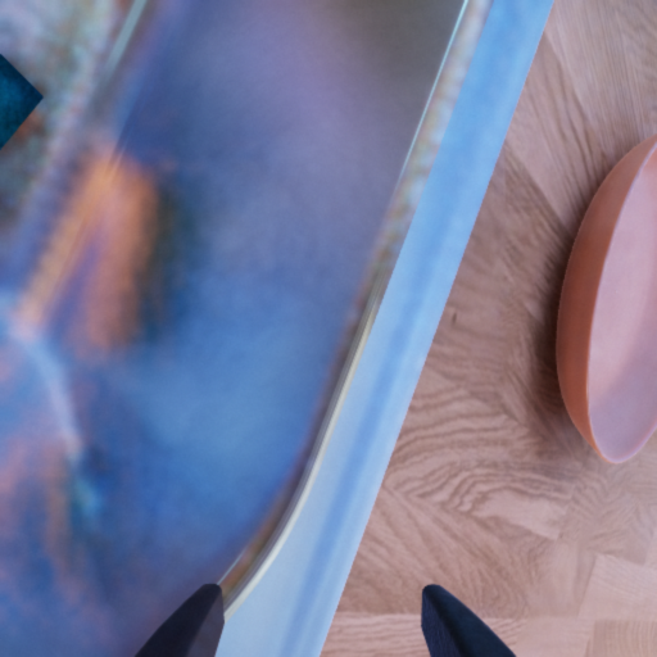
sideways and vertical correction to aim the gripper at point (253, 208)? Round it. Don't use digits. Three centimetres to the left / nine centimetres up
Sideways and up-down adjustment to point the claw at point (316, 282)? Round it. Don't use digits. Zero centimetres to the left / six centimetres up
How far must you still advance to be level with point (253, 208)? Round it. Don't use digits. Twelve centimetres
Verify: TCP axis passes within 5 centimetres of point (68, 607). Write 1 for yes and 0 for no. 0
